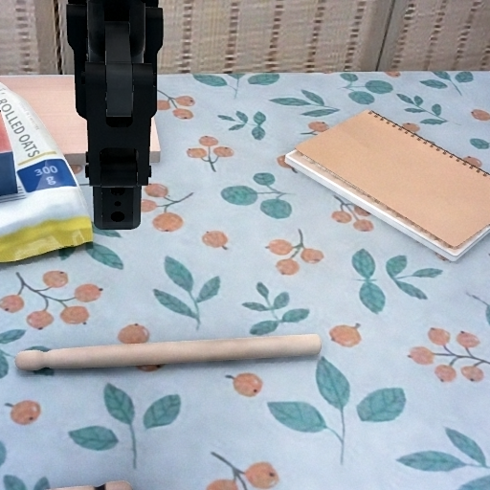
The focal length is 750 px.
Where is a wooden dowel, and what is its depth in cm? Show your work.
Pixel: (282, 349)
Edges: (14, 361), (321, 344)
Size in the image = √((321 − 14)² + (361 − 344)²) = 307 px
Physical size ≈ 23.4 cm
Depth = focal length × physical size ÷ size in the image = 750 × 23.4 ÷ 307 = 57.2 cm
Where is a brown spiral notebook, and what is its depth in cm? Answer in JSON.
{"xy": [449, 213], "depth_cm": 74.1}
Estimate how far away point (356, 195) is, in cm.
75.2
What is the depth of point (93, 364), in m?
0.561
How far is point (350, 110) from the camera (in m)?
0.890
